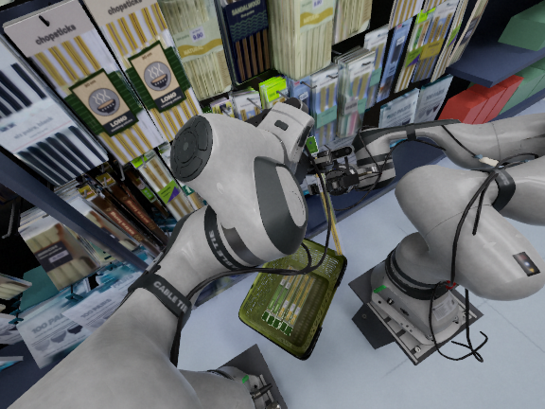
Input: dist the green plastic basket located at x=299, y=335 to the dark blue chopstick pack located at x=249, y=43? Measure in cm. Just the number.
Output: 111.2
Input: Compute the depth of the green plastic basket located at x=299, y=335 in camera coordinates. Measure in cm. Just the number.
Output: 108.2
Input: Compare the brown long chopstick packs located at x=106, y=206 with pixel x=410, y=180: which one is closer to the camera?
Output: pixel x=410, y=180
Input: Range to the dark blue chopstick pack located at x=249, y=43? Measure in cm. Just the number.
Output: 63.0
